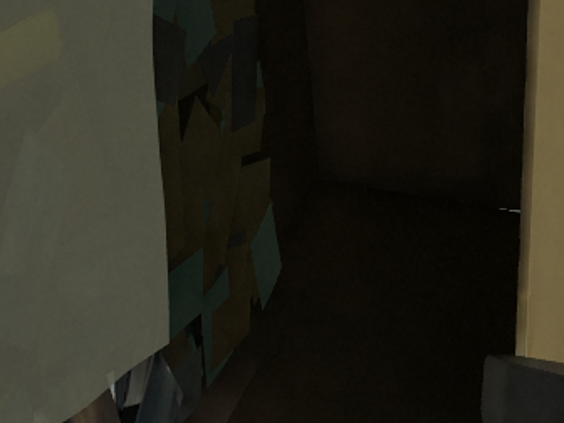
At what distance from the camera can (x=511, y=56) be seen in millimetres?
552

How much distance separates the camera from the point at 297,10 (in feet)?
1.85

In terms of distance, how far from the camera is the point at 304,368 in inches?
19.71

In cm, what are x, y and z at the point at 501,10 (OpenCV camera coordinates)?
(9.3, -8.5, 54.2)

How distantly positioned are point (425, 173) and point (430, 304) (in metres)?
0.09

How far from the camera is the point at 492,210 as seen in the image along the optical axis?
0.60 metres

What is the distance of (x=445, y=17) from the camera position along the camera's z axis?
55.3 cm

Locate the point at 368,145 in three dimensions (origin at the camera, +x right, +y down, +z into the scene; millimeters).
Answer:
(41, -31, 603)

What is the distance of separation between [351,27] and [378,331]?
0.469 feet

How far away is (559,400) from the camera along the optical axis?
0.526 ft

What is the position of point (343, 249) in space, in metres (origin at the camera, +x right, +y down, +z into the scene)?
(0.028, 0.017, 0.571)

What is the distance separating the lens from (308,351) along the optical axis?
510 millimetres

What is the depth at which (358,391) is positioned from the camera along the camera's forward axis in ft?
1.59

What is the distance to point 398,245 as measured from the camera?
1.882ft
